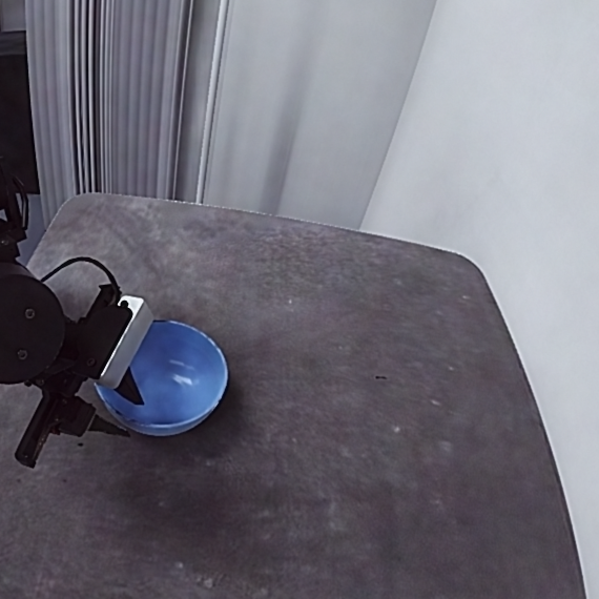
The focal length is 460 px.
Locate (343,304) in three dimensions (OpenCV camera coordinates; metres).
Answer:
(0.063, 0.006, 0.668)

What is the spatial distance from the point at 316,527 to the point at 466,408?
0.27 m

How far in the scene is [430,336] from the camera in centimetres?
66.7

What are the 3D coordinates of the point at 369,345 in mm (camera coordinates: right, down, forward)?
(95, 60, 622)

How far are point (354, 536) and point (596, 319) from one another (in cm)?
42.2

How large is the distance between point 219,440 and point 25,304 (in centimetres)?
29.7

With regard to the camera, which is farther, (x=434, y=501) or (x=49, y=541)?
(x=434, y=501)

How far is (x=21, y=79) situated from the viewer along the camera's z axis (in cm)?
151.4

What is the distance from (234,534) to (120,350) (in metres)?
0.23

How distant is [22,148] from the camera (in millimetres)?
1731

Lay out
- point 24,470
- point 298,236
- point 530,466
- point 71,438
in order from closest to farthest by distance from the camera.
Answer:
point 24,470 < point 71,438 < point 530,466 < point 298,236

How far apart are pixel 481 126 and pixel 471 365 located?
1.751 feet

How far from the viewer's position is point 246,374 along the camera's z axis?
0.54 m

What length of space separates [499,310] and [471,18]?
27.65 inches

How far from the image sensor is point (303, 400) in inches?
20.82

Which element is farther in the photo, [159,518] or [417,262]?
[417,262]

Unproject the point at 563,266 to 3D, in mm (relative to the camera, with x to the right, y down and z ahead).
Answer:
(399, -56, 624)

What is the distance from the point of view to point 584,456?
511 millimetres

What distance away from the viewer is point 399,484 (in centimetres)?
47.9

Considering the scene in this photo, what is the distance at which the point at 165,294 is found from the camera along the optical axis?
596 mm

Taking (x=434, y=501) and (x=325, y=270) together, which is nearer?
(x=434, y=501)

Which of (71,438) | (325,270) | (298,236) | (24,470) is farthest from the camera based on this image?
(298,236)

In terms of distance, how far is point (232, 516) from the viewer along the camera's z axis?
0.41 metres
